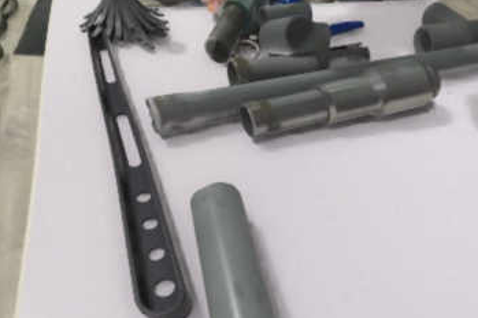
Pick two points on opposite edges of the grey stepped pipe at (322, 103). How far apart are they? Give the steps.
Actual size ≈ 14.3 cm
Endpoints: (242, 123), (439, 76)
Apparent size = √((439 − 242)² + (123 − 76)²) = 203 px
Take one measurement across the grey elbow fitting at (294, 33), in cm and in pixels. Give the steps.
Actual size ≈ 5.9 cm
Endpoints: (258, 38), (329, 30)
Apparent size = √((329 − 258)² + (38 − 30)²) = 71 px
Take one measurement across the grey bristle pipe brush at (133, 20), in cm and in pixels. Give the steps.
Actual size ≈ 6.4 cm
Endpoints: (87, 14), (165, 25)
Apparent size = √((165 − 87)² + (25 − 14)²) = 79 px
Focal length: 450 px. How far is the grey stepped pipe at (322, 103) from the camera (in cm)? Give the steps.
Depth = focal length × actual size ÷ apparent size = 450 × 14.3 ÷ 203 = 31.7 cm
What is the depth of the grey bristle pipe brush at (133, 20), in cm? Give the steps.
Depth = focal length × actual size ÷ apparent size = 450 × 6.4 ÷ 79 = 36.5 cm
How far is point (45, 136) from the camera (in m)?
0.290
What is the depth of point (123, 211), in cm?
23.1
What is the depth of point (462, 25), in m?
0.388
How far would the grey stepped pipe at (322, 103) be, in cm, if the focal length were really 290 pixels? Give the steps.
Depth = focal length × actual size ÷ apparent size = 290 × 14.3 ÷ 203 = 20.4 cm
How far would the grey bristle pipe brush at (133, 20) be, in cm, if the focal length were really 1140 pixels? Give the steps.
Depth = focal length × actual size ÷ apparent size = 1140 × 6.4 ÷ 79 = 92.4 cm
